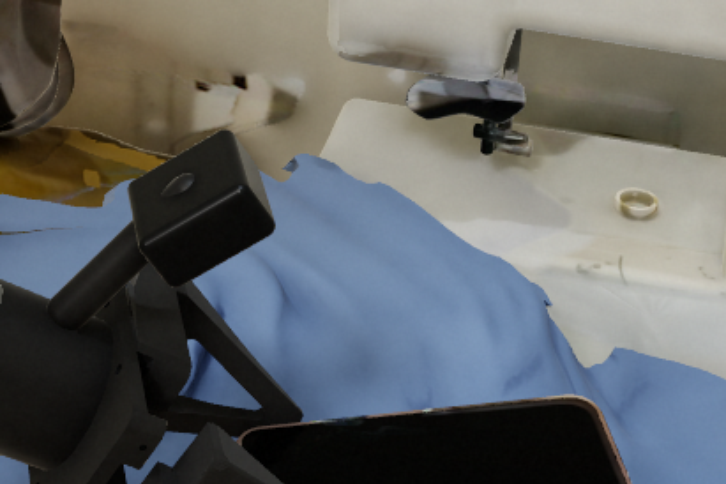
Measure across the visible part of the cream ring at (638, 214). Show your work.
Physical size ≈ 2.5 cm
Edges: (614, 204), (658, 204)
Size in pixels = 658 − 614 = 44 px
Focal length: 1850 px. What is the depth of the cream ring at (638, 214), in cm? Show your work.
Depth = focal length × physical size ÷ size in pixels = 1850 × 2.5 ÷ 44 = 105.1 cm
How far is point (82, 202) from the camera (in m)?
1.003
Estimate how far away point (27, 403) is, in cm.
61.9
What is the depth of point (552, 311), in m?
0.984
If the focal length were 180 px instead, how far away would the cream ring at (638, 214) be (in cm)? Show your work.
Depth = focal length × physical size ÷ size in pixels = 180 × 2.5 ÷ 44 = 10.2 cm
